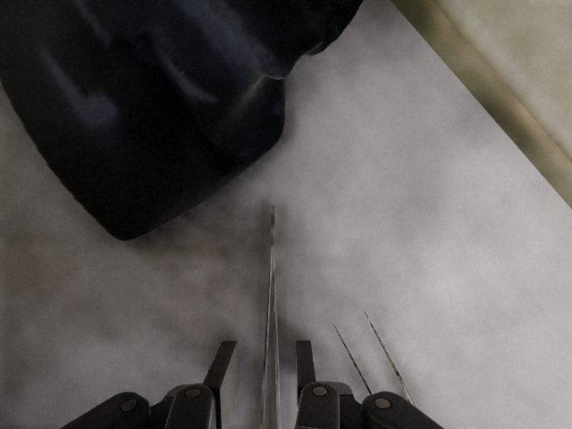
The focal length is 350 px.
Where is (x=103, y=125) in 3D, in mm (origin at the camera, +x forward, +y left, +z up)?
(101, 54, 26)

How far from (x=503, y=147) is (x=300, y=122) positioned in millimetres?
88

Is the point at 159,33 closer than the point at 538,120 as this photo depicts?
Yes

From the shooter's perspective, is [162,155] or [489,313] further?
[489,313]

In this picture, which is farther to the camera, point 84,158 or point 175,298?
point 175,298

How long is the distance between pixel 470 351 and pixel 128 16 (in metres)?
0.18

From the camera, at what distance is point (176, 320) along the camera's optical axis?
15.8cm

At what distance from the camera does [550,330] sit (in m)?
0.15

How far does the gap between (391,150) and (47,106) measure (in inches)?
5.06

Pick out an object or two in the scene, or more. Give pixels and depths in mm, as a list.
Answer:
- metal tweezers (273, 220): 146 mm

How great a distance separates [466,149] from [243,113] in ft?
0.32

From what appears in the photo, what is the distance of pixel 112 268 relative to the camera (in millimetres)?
157

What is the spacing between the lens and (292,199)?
153 millimetres

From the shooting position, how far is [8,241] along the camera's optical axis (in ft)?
0.52

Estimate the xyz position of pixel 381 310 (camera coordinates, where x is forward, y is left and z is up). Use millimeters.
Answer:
(156, -43, -43)

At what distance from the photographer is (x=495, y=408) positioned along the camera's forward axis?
0.16 metres

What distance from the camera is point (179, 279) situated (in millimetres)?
157

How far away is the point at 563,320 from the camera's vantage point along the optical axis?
0.15 meters
